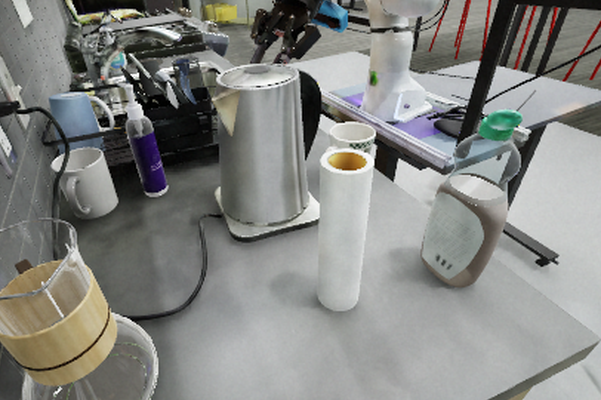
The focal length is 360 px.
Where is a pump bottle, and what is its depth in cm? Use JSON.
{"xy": [144, 138], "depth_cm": 63.1}
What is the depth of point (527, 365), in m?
0.386
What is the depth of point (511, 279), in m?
0.479
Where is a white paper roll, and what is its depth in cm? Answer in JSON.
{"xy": [344, 249], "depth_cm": 39.7}
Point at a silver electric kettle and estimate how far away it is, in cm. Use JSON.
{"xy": [250, 101], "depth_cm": 47.4}
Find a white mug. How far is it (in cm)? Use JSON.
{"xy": [83, 197], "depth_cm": 63.0}
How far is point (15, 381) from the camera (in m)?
0.352
